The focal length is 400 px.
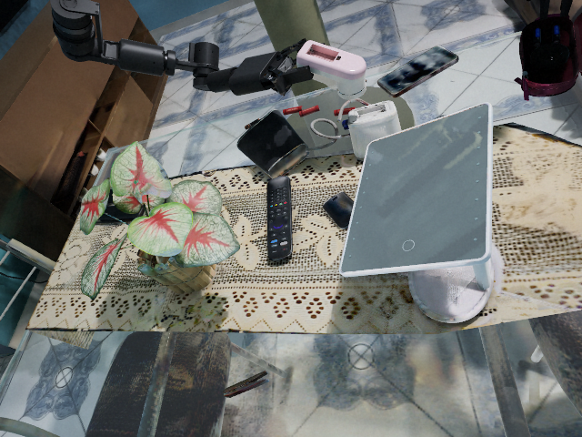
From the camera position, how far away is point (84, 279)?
0.571 meters

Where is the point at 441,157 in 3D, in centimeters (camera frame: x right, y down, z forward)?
(17.8, -7.2, 47.0)

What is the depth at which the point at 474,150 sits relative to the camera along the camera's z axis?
1.453 ft

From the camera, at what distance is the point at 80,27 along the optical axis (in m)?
0.775

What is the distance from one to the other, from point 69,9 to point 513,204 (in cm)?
85.7

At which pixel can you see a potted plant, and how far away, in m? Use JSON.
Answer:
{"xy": [193, 235], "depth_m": 0.629}

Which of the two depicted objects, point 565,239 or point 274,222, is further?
point 274,222

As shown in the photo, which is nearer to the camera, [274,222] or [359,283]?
[359,283]

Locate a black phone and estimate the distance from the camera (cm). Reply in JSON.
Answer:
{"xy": [429, 66], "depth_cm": 88.1}

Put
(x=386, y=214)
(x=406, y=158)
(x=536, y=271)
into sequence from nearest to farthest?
(x=386, y=214), (x=406, y=158), (x=536, y=271)

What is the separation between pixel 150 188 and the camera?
0.592 meters

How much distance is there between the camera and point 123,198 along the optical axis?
65.9cm

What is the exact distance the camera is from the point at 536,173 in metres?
0.644

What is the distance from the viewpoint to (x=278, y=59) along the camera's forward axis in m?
0.803

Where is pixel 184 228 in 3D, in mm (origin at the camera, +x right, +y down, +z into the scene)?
(-145, 13, 538)

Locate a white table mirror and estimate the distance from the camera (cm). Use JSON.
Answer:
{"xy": [425, 185], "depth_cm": 46.1}

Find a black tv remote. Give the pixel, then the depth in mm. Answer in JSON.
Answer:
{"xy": [282, 196], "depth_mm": 795}

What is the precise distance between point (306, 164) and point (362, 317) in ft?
1.218

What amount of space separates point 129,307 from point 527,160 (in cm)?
77.9

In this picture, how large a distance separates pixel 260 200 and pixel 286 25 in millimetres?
517

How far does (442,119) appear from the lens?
505 millimetres
